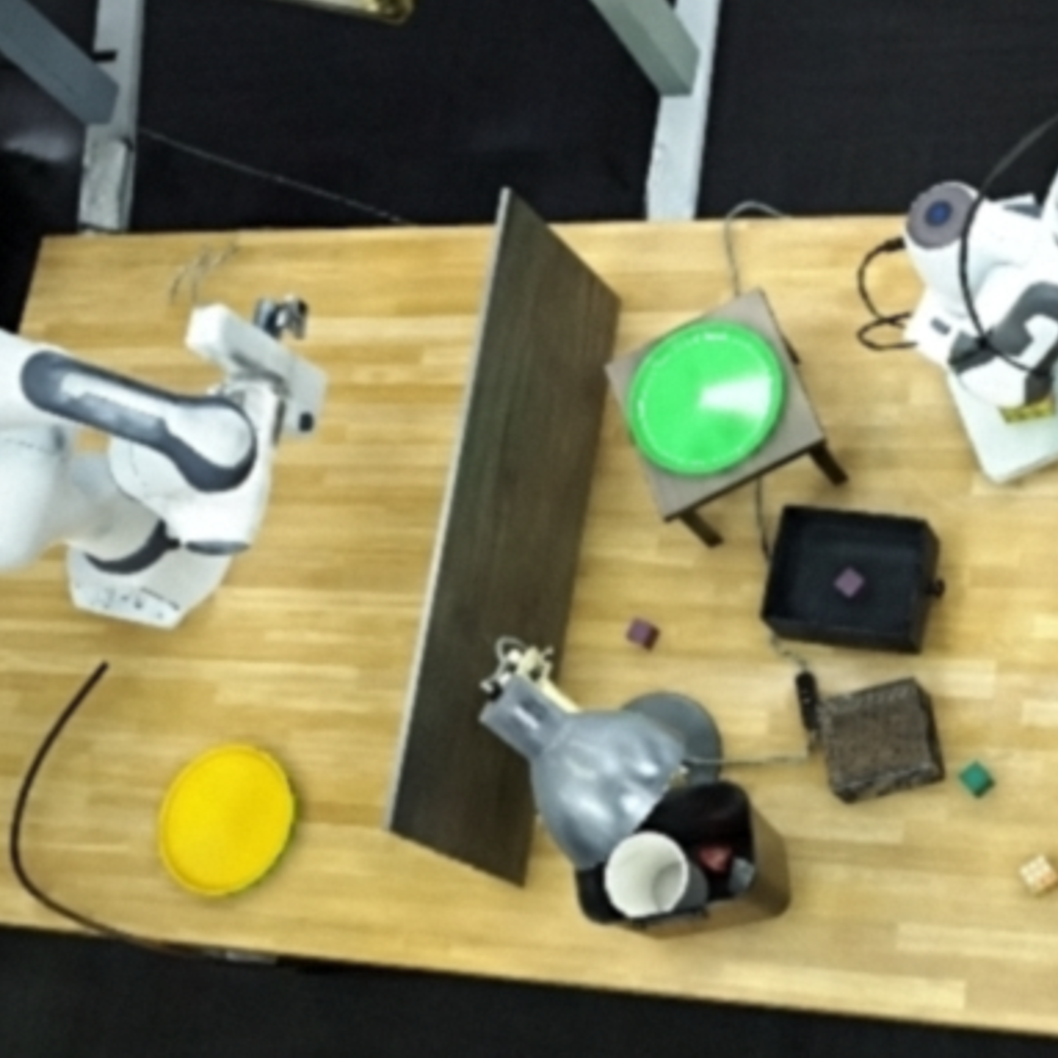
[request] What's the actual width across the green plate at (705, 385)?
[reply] Roughly 17 cm
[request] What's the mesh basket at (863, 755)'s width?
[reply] Roughly 12 cm
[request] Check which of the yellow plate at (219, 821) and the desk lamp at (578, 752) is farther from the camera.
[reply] The yellow plate
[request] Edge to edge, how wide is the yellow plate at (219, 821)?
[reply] Roughly 17 cm
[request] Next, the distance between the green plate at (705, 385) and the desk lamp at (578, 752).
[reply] Roughly 58 cm
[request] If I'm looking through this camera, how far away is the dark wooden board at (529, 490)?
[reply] Roughly 250 cm
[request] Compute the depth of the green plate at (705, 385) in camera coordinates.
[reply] Roughly 246 cm
